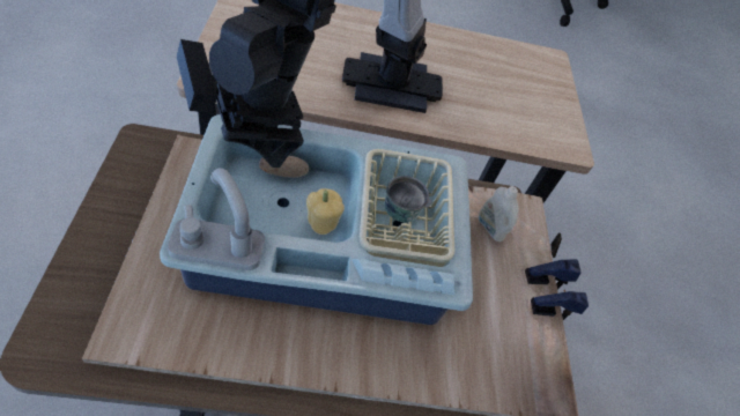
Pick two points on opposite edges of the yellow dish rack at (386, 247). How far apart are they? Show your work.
True size: about 13.0 cm
Edges: (362, 203), (453, 211)
Apparent size = sqrt((453 - 362)^2 + (211 - 203)^2) = 91 px
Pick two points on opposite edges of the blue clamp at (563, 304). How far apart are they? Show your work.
True size: about 7.7 cm
Edges: (533, 312), (587, 299)
Apparent size = sqrt((587 - 533)^2 + (312 - 299)^2) = 56 px
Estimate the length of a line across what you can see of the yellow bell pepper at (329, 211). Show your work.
True size: about 4.9 cm
Edges: (307, 211), (343, 211)
Apparent size = 343 - 307 = 36 px
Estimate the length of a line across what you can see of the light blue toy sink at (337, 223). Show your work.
True size: about 39.1 cm
Edges: (180, 197), (470, 246)
Apparent size = sqrt((470 - 180)^2 + (246 - 197)^2) = 294 px
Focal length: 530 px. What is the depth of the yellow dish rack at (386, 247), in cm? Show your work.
Depth = focal length * true size / apparent size = 530 * 13.0 / 91 = 75.7 cm
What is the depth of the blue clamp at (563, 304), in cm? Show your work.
Depth = focal length * true size / apparent size = 530 * 7.7 / 56 = 72.9 cm
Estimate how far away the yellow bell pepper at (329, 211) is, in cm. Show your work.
Depth = focal length * true size / apparent size = 530 * 4.9 / 36 = 72.1 cm
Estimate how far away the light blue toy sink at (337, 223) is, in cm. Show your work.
Depth = focal length * true size / apparent size = 530 * 39.1 / 294 = 70.5 cm
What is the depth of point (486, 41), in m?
1.223
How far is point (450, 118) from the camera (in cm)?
103.4
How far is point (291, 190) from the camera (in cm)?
80.3
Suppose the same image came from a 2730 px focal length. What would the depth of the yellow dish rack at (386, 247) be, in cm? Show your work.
Depth = focal length * true size / apparent size = 2730 * 13.0 / 91 = 390.0 cm
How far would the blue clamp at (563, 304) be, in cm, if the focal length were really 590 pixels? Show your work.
Depth = focal length * true size / apparent size = 590 * 7.7 / 56 = 81.1 cm
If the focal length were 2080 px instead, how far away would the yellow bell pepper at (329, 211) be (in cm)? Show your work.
Depth = focal length * true size / apparent size = 2080 * 4.9 / 36 = 283.1 cm
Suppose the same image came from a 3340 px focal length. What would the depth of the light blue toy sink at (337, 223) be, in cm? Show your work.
Depth = focal length * true size / apparent size = 3340 * 39.1 / 294 = 444.2 cm
